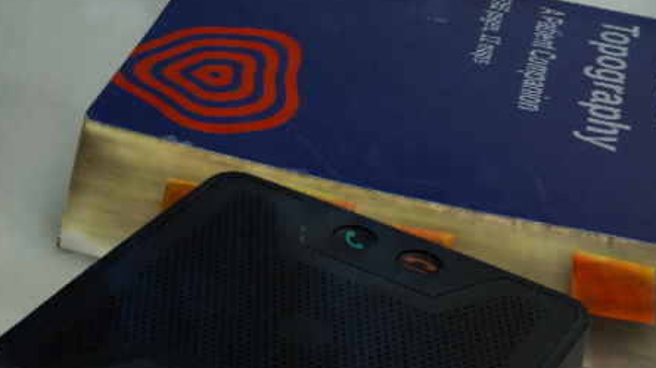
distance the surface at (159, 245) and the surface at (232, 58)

165 mm

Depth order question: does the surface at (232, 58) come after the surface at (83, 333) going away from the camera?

yep

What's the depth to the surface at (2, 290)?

561 mm

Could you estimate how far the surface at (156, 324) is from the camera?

434 mm

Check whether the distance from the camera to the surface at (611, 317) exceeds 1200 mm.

nope

